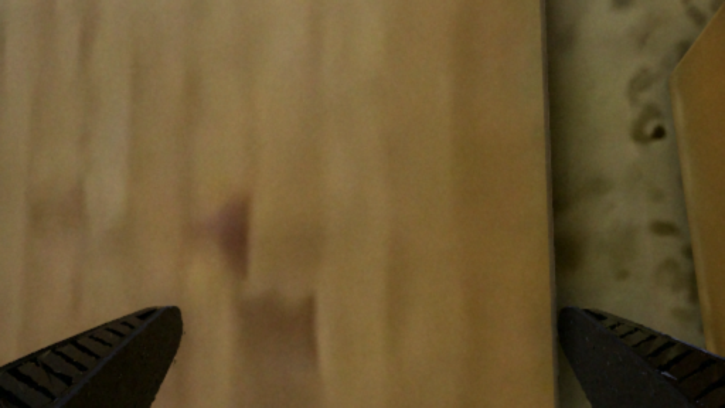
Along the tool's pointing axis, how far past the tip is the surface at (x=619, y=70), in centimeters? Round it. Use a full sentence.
In the gripper's forward direction, the gap from the tips to the surface at (x=619, y=70) measures 2 cm.
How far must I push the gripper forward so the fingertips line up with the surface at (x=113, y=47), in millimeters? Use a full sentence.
Only counting the approach direction, the surface at (x=113, y=47) is forward of the fingertip plane by 49 mm.
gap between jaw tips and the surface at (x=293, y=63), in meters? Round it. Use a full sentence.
The straight-line distance between the gripper tips and the surface at (x=293, y=63) is 0.07 m.
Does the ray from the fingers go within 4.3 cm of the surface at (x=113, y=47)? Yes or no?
No.
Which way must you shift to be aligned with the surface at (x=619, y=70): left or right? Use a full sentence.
Aligning the TCP with the surface at (x=619, y=70) requires a shift to the right.
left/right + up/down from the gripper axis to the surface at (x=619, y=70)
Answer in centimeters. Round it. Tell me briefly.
Shift 7 cm to the right and 6 cm up.
